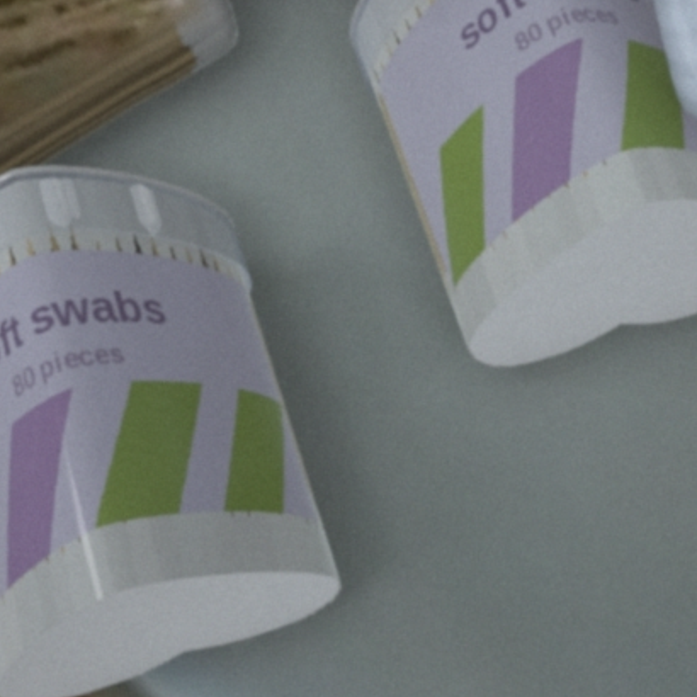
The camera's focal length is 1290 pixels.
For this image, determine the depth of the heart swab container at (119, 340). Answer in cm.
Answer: 20.6cm
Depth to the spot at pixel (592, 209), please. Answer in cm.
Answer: 20.8cm
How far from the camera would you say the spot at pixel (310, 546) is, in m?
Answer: 0.212m
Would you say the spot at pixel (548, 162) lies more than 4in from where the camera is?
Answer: yep
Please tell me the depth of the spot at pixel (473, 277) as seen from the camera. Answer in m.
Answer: 0.228m
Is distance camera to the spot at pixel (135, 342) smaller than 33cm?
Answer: yep
